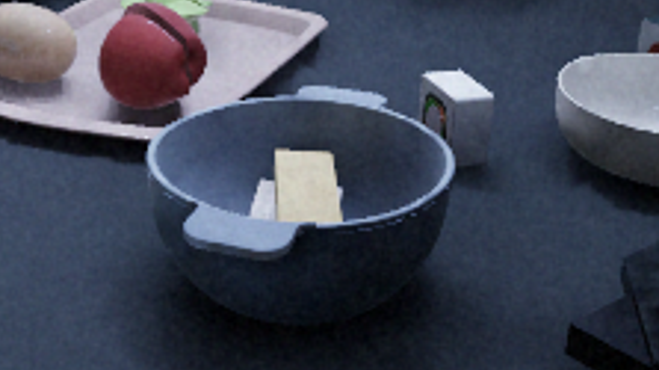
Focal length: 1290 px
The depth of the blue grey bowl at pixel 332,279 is 18.0 in.
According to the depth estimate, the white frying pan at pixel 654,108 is 27.1 in from the camera.
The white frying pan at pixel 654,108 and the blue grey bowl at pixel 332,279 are 11.7 in apart.
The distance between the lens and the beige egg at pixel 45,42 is 26.0 in.
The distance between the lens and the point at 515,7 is 33.9 in.
